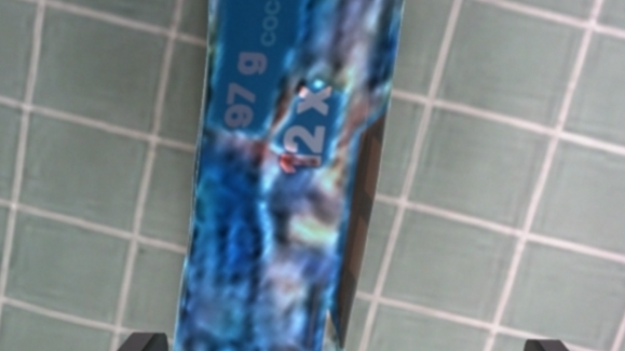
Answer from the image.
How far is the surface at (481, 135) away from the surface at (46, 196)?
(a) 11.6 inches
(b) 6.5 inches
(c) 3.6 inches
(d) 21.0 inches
b
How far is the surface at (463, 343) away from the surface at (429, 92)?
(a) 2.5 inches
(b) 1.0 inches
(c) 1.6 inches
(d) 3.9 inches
d
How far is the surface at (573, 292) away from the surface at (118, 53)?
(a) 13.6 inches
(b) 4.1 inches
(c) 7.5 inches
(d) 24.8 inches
c
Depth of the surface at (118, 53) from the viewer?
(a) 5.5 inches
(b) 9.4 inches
b
